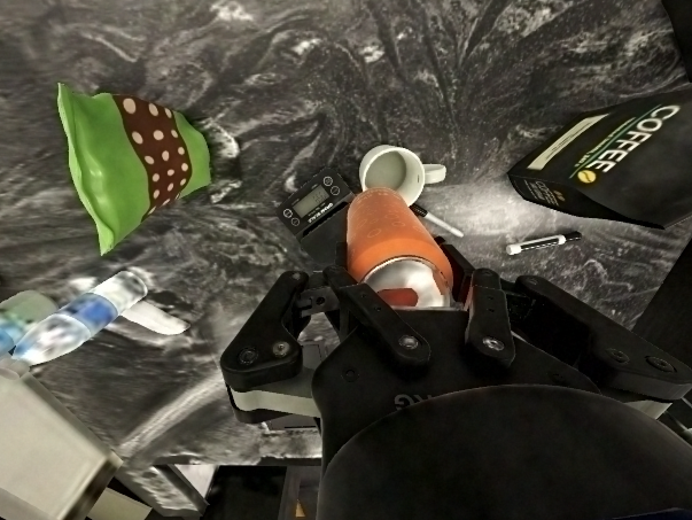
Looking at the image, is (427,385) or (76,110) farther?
(76,110)

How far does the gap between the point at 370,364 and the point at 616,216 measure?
359mm

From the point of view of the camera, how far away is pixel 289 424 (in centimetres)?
74.8

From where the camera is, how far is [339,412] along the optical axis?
60mm

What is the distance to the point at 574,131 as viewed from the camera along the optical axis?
33.1 centimetres

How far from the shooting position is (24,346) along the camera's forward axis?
33.9 cm

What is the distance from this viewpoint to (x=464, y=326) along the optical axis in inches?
3.51

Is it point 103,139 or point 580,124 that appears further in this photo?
point 580,124

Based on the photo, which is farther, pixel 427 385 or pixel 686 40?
pixel 686 40

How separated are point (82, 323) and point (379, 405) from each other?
56.0 centimetres

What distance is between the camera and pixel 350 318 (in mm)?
98

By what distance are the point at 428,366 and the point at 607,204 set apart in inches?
13.01

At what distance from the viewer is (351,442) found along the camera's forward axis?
0.151 feet

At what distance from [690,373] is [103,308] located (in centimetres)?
64.3

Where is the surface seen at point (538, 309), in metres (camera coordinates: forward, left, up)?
(0.119, -0.095, -0.024)

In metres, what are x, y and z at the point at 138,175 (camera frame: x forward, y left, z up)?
(0.261, 0.232, 0.095)

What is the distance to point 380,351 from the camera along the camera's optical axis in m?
0.078
